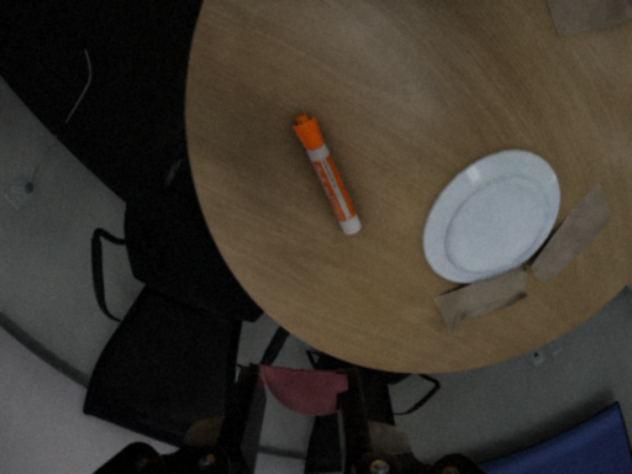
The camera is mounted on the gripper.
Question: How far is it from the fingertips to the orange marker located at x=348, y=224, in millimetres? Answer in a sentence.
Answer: Distance from the claw tips to the orange marker located at x=348, y=224 is estimated at 175 millimetres.

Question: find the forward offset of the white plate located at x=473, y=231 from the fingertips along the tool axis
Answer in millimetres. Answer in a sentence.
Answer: The gripper's remaining advance to be level with the white plate located at x=473, y=231 is 174 millimetres.

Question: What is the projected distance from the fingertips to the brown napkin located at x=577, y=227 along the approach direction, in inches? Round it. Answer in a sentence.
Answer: For the fingertips to be even with the brown napkin located at x=577, y=227, the arm must advance 7 inches.

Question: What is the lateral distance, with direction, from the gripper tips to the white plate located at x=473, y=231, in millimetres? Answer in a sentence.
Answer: To be in line with the white plate located at x=473, y=231, the fingertips should slide 175 millimetres right.

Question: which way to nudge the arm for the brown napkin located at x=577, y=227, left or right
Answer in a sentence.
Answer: To bring the tool in line with the brown napkin located at x=577, y=227, nudge it right.

